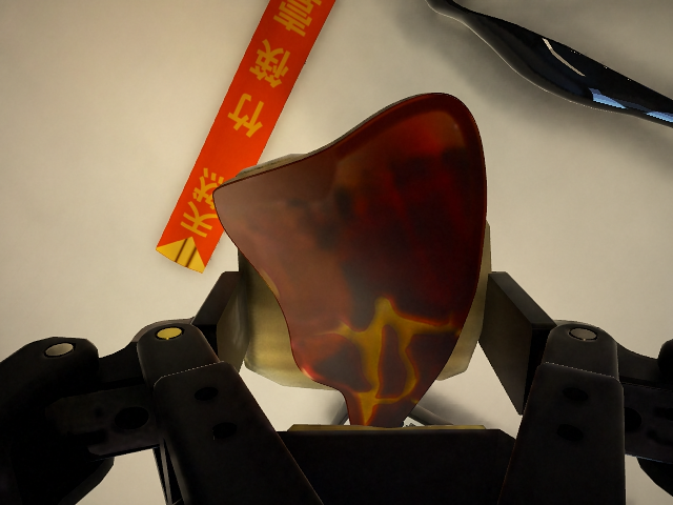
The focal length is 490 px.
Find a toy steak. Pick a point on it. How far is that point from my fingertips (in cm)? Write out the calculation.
Where the fingertips would meet: pixel (362, 293), depth ~ 14.7 cm
Toy steak: pixel (350, 288), depth ~ 12.4 cm
Ahead = object depth - fingertip depth = 12.4 - 14.7 = -2.3 cm
Right of the fingertips ~ -0.4 cm
Down from the fingertips ~ -0.3 cm
Straight-line distance = sqrt(ahead**2 + right**2 + down**2) = sqrt((-2.3)**2 + (-0.4)**2 + (-0.3)**2) = 2.4 cm
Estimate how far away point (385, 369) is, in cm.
13.1
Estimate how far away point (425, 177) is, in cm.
11.6
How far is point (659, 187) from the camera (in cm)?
24.5
